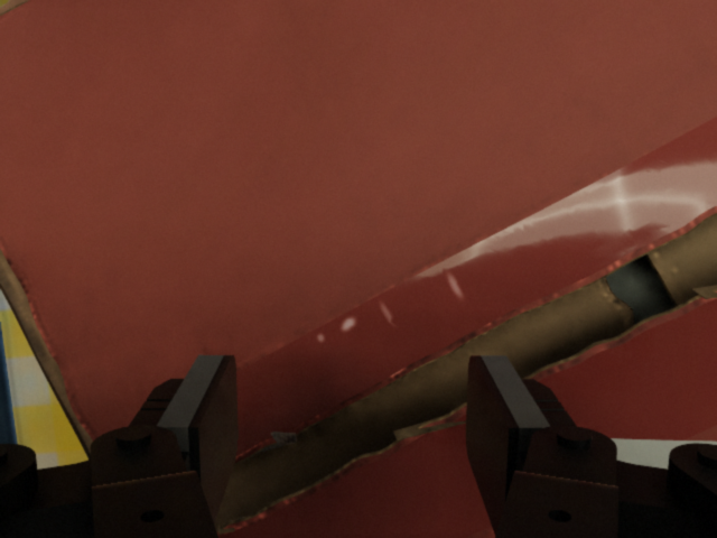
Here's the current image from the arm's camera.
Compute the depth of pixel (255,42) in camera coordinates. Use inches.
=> 8.5 inches
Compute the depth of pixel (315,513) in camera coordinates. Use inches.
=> 7.9 inches
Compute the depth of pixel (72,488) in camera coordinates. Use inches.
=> 4.4 inches
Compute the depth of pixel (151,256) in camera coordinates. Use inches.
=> 8.7 inches
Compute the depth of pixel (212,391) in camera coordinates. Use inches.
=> 5.3 inches
